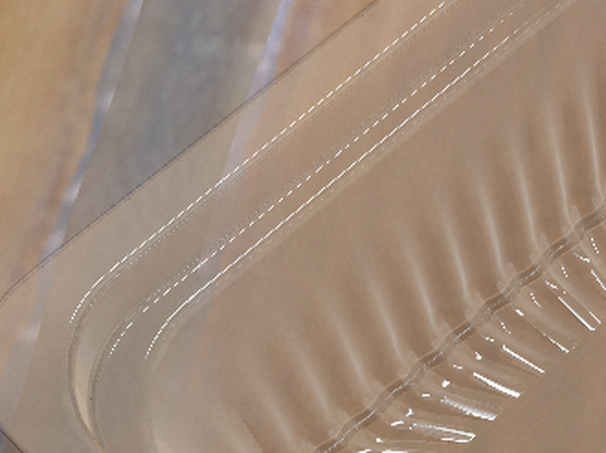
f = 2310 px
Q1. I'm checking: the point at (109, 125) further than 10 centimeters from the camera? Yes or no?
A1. Yes

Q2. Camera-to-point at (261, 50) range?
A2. 29 centimeters

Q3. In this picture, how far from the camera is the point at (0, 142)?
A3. 29 centimeters

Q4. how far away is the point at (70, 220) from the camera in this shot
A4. 28 centimeters

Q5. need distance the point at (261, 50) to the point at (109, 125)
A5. 2 centimeters

